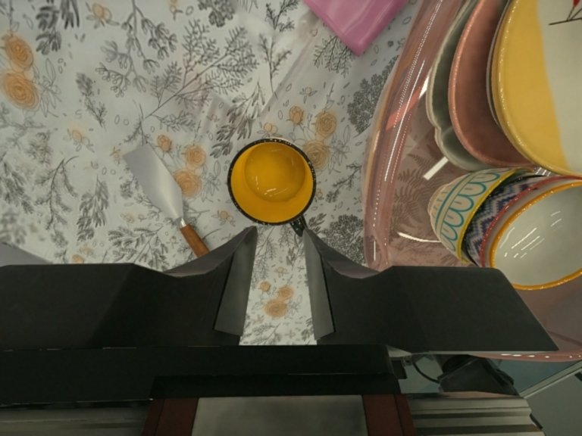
- Guess how far the yellow rimmed bowl at 448,221 is from the lens. (in millimetres)
- About 236 mm.
- does the spot at 244,169 sit further than 100 mm away from the lens
(yes/no)
- Yes.
- Which of the spot at 80,303 and the yellow cup at 276,194 is the camera farther from?
- The yellow cup at 276,194.
- Taking 400 mm as the threshold, is the metal spatula at 154,179 beyond it from the camera? (yes/no)
- No.
- Report the point-to-point distance between the metal spatula at 154,179 and the yellow rimmed bowl at 448,221. (in millimetres)
- About 377 mm.
